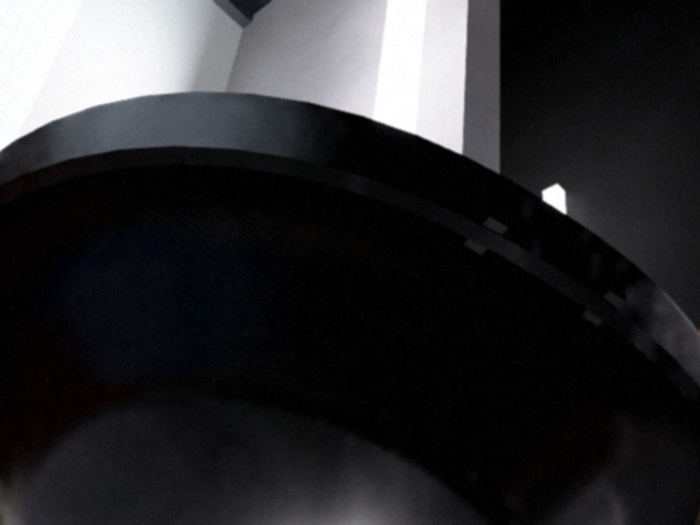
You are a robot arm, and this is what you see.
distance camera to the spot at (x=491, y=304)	5.7 cm
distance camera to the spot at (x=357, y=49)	58.7 cm
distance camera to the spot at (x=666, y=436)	6.4 cm
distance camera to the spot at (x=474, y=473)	5.8 cm
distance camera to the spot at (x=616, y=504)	6.6 cm
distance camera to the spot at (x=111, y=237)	5.8 cm
